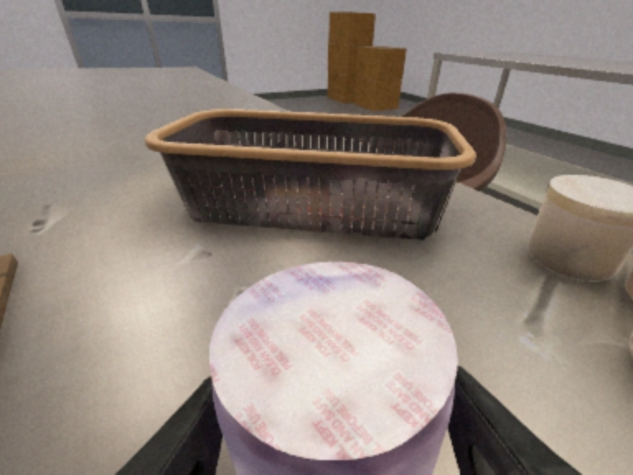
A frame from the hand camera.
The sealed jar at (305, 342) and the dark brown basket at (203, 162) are twenty-two centimetres apart.
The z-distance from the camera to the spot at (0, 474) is fourteen centimetres.
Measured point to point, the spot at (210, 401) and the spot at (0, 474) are thirteen centimetres apart.
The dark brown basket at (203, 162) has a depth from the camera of twenty-seven centimetres.
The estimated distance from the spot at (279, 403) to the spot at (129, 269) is twenty-three centimetres.
